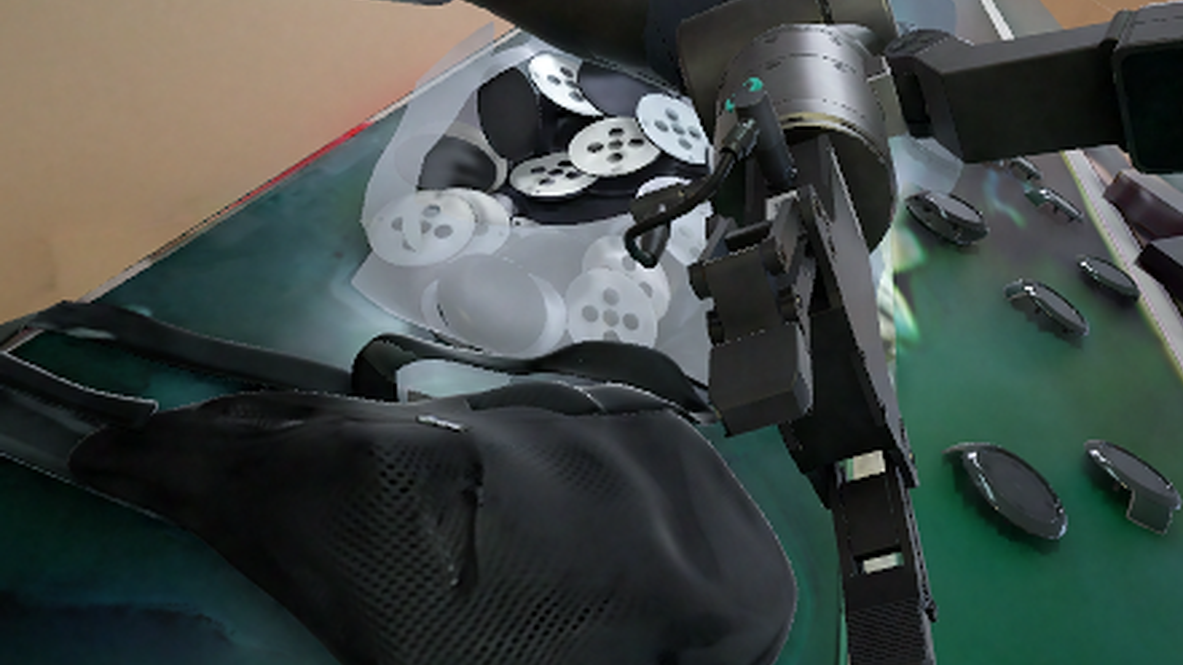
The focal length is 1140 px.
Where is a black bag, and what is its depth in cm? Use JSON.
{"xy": [586, 556], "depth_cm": 44.8}
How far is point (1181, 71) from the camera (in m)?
0.30
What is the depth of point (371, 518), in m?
0.41
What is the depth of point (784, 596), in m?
0.57
